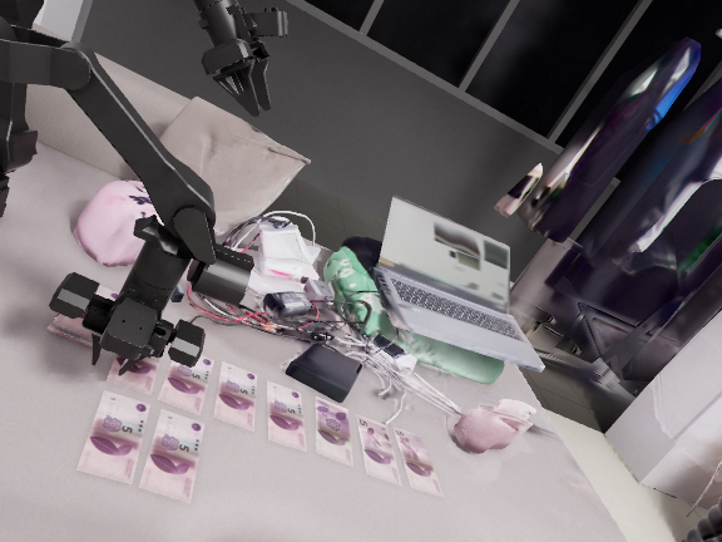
Guess how far the black box at (331, 370) is from the lens. (Unit: inches)
=> 39.4 inches.
Can you tell how far the white charger block at (272, 245) is from the camera in inches?
=> 48.2 inches.
18 inches — is the small pink cloth at (473, 428) closer than that to the camera?
=> No.
Estimate the real-world distance between the black box at (331, 370) and the purple banknote at (123, 428). (Unit: inches)
=> 15.8 inches.
Tell me the distance from the viewpoint to the purple banknote at (123, 428). (Unit: inches)
=> 26.8 inches.
Could you estimate how far the silver laptop at (444, 274) is from the camera in inches?
=> 57.6 inches.
